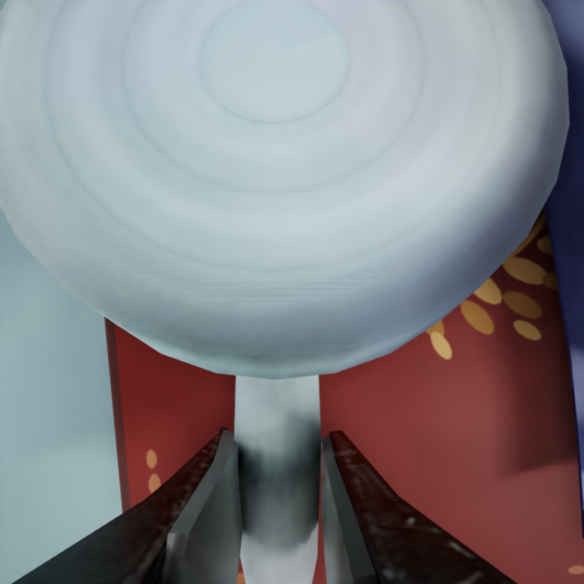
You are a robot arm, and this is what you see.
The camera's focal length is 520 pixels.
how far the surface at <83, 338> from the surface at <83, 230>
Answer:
12.8 cm
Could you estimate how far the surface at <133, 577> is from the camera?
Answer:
5.0 cm
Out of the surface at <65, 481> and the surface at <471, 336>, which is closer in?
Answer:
The surface at <471, 336>
